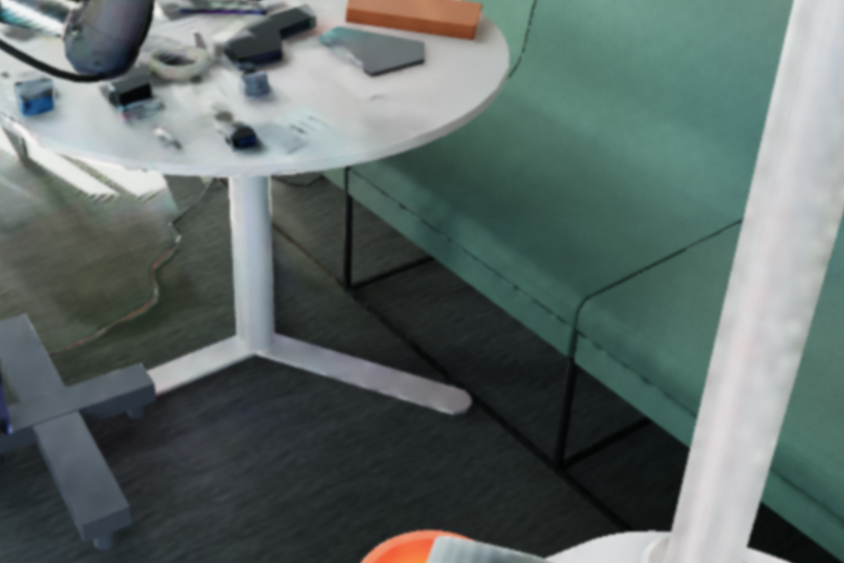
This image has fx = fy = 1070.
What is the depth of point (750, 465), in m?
0.34
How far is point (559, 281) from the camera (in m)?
1.95
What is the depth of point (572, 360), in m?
1.96
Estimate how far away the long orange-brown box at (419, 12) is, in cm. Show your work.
Real size ≈ 27.3 cm
Opposite edges: (346, 2), (479, 21)
Apparent size = √((479 - 346)² + (21 - 2)²) = 134 px
Depth = focal length × real size / apparent size = 1070 × 27.3 / 134 = 218.0 cm
